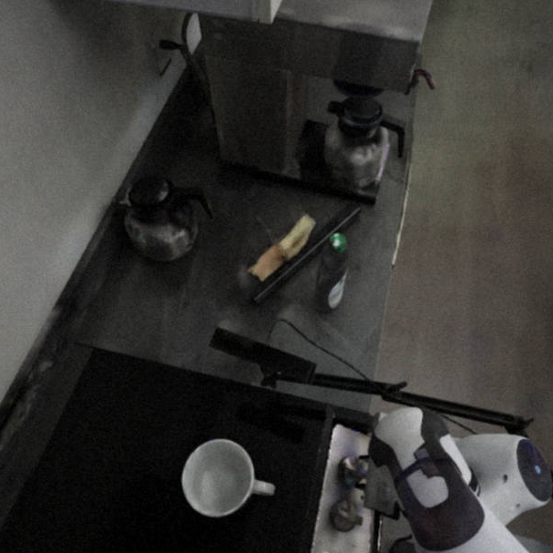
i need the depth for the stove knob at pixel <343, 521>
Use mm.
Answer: 810 mm
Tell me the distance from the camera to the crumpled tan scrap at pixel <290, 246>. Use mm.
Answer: 1095 mm
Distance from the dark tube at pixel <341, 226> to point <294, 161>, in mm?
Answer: 226 mm
